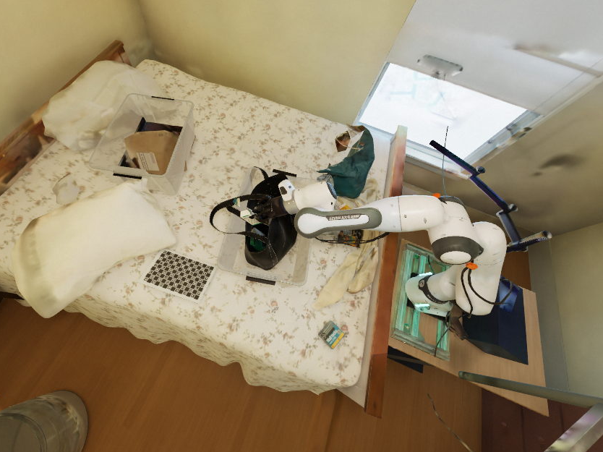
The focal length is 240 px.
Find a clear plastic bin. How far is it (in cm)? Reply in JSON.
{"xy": [170, 108], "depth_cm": 142.2}
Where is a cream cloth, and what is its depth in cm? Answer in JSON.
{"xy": [364, 274], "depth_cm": 124.9}
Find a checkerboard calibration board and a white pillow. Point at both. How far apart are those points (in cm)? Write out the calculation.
Checkerboard calibration board: pixel (175, 275), depth ≈ 117.8 cm
White pillow: pixel (88, 243), depth ≈ 106.3 cm
Offset across the image ≈ 37.6 cm
Depth offset = 117.8 - 106.3 = 11.5 cm
Total distance = √(offset across the image² + depth offset²) = √(37.6² + 11.5²) = 39.3 cm
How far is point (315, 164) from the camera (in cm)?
159.7
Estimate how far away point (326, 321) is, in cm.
115.8
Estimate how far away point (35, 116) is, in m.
1.386
